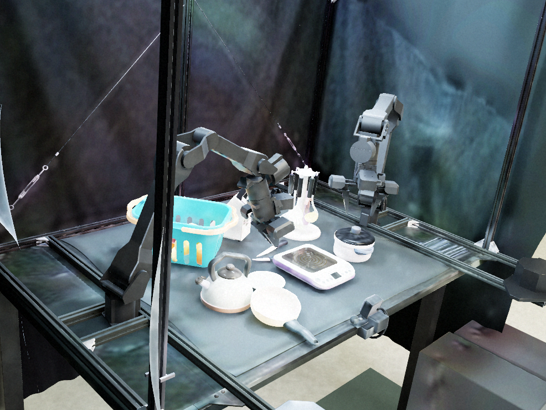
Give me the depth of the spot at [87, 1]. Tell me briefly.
Its depth is about 4.7ft.
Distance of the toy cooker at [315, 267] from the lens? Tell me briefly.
Estimated at 4.9ft.
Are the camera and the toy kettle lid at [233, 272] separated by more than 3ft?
Yes
